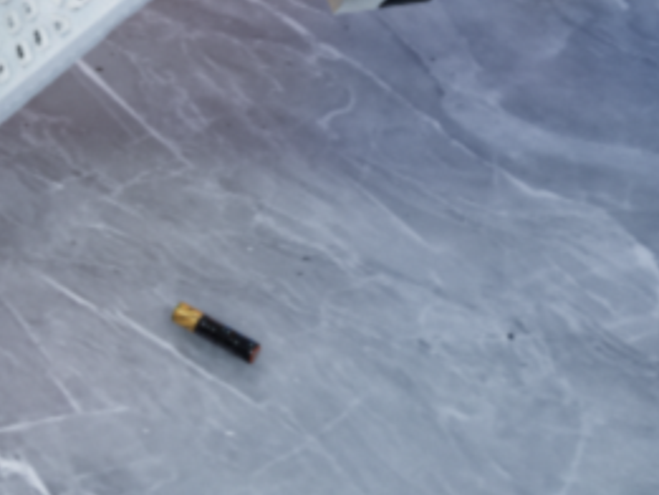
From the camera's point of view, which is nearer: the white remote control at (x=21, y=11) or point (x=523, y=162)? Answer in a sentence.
The white remote control at (x=21, y=11) and point (x=523, y=162) differ in depth, and the closer of them is the white remote control at (x=21, y=11).
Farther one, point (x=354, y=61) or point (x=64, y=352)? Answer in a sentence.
Between point (x=354, y=61) and point (x=64, y=352), the one lying at greater depth is point (x=354, y=61).
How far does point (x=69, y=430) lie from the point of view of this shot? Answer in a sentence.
In this image, the depth of point (x=69, y=430) is roughly 82.3 cm.
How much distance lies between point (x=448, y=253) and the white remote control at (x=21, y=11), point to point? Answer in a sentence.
The distance from point (x=448, y=253) to the white remote control at (x=21, y=11) is 29.3 cm.
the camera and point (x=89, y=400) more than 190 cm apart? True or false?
False
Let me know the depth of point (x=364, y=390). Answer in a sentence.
Point (x=364, y=390) has a depth from the camera of 87.2 cm.
